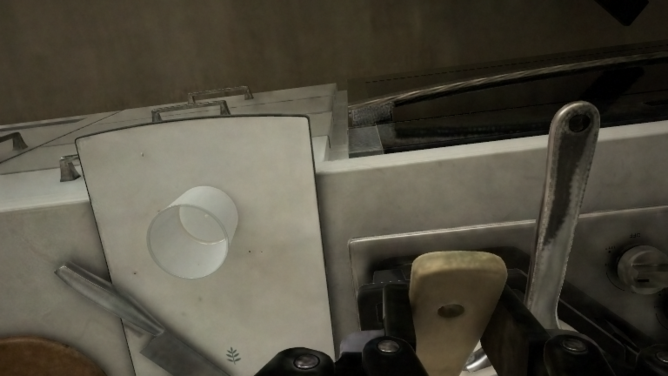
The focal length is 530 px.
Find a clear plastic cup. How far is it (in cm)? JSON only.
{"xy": [201, 216], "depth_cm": 49.6}
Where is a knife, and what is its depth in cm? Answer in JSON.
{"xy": [83, 283], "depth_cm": 50.9}
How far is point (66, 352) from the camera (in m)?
0.549
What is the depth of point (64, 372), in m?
0.556
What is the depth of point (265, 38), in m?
1.364
